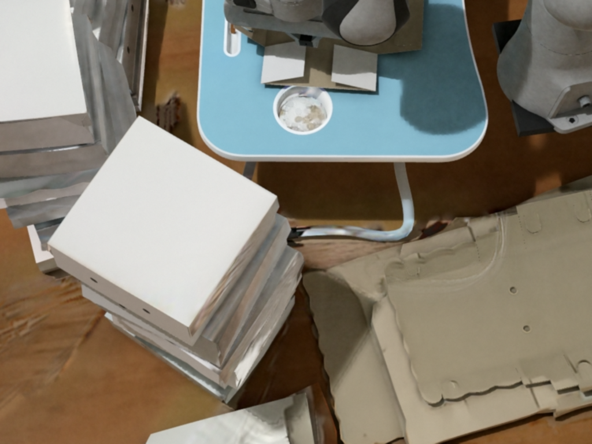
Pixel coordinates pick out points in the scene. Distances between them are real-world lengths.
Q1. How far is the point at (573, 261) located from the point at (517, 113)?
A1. 0.28 m.

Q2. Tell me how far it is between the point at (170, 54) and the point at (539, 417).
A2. 0.81 m.

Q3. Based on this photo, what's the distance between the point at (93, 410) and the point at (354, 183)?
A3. 0.52 m.

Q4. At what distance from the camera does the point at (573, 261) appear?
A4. 1.89 m.

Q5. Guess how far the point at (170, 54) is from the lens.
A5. 2.07 m.

